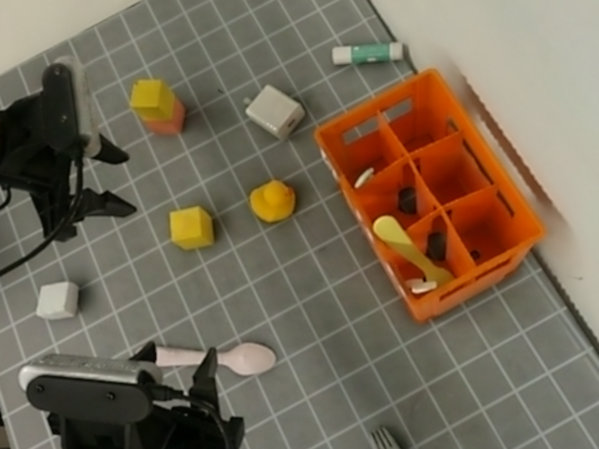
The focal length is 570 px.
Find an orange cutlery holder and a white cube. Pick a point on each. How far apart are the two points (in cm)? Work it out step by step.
Orange cutlery holder: at (471, 195), depth ≈ 52.5 cm
White cube: at (59, 303), depth ≈ 63.8 cm
Gap in the image plane ≈ 45.1 cm
Depth gap = 63.8 − 52.5 = 11.3 cm
Total distance = √(gap in the image plane² + depth gap²) = √(45.1² + 11.3²) = 46.5 cm
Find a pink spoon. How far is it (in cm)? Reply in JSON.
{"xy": [259, 360], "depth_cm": 61.3}
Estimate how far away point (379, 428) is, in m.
0.59
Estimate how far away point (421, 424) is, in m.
0.59
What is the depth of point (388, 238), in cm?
51.3
